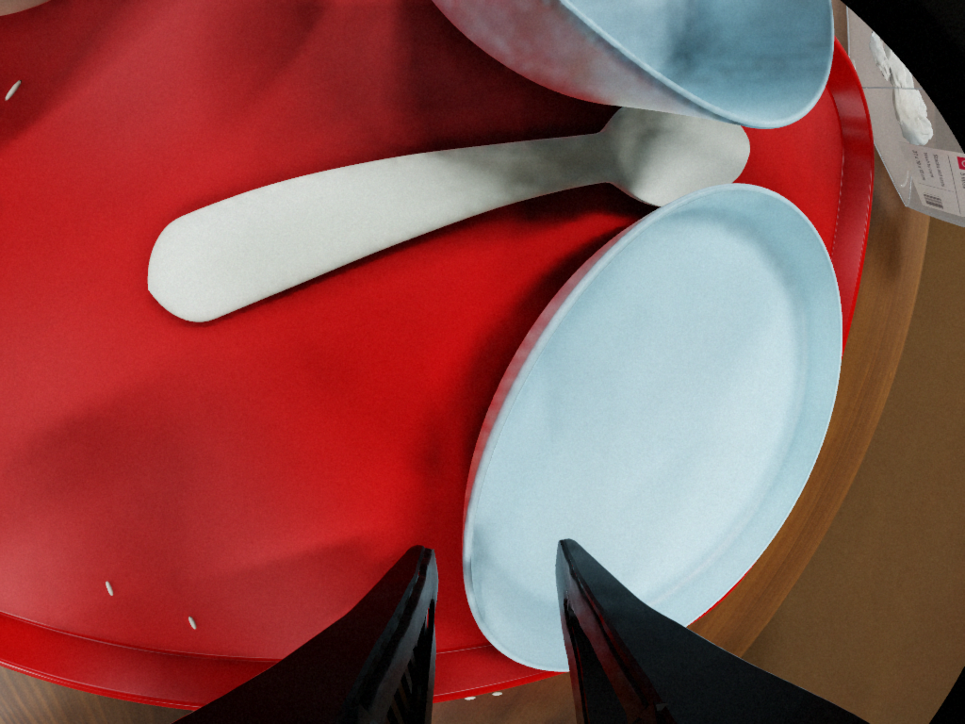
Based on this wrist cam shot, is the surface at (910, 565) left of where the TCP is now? no
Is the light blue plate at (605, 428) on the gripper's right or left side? right
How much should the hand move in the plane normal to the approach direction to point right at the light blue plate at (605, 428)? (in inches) right: 1.4 in / up: 0.6 in
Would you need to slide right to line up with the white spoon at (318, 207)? no
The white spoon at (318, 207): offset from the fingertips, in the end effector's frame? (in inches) left: 1.3 in / up: 3.1 in / forward: 0.4 in
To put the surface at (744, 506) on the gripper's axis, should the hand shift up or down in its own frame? down
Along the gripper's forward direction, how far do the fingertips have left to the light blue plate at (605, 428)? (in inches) 1.6 in
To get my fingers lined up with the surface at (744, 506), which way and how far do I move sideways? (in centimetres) right: 13.0 cm
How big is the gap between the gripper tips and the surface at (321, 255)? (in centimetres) 7.7 cm
